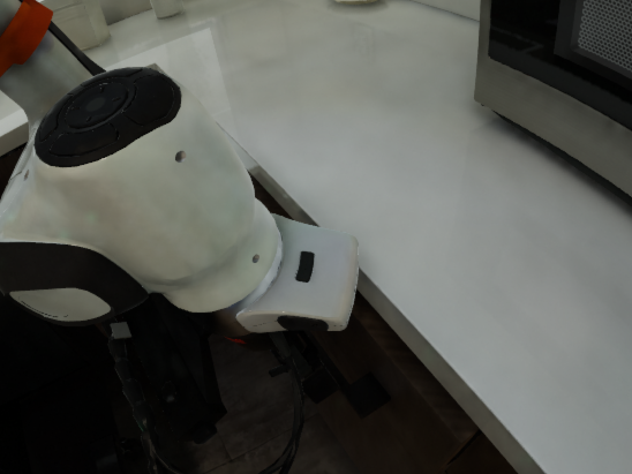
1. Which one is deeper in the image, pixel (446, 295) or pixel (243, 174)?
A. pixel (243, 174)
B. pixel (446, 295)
B
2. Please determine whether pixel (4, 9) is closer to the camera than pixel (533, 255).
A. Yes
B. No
A
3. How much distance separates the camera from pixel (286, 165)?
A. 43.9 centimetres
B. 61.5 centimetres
A
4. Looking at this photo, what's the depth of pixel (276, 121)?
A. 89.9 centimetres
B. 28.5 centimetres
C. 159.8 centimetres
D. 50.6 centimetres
D
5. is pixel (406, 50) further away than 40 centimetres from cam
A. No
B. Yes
B
